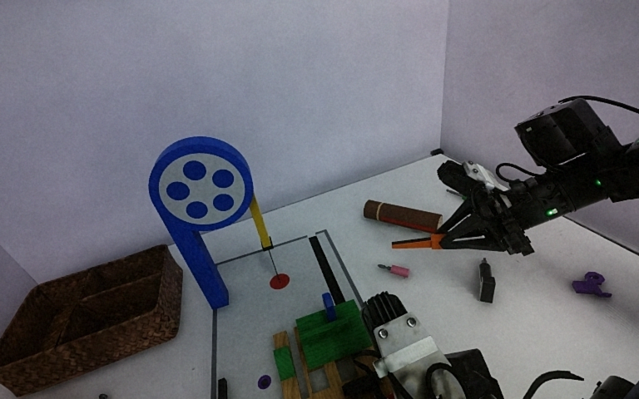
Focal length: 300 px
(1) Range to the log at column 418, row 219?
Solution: 0.64 m.
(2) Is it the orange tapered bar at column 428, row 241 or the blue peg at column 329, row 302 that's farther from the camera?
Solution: The orange tapered bar.
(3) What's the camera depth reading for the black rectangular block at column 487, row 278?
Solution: 0.49 m.
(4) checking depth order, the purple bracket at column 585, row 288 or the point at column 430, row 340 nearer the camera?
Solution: The point at column 430, row 340.
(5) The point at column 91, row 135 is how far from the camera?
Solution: 0.63 m.
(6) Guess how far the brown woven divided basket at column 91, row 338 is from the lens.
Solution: 0.48 m.
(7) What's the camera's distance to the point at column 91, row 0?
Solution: 0.53 m.
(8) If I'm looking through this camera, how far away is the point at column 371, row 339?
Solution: 0.25 m.
